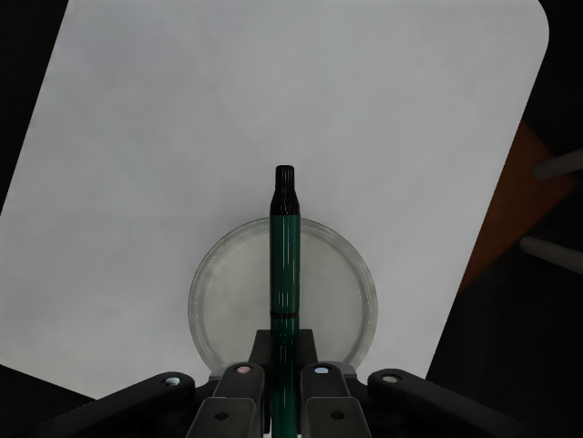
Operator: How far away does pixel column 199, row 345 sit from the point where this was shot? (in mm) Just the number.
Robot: 201
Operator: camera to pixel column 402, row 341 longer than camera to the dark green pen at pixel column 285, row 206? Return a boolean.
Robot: true
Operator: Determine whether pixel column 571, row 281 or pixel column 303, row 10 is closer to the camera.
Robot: pixel column 303, row 10
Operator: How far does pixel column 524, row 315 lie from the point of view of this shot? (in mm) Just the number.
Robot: 974
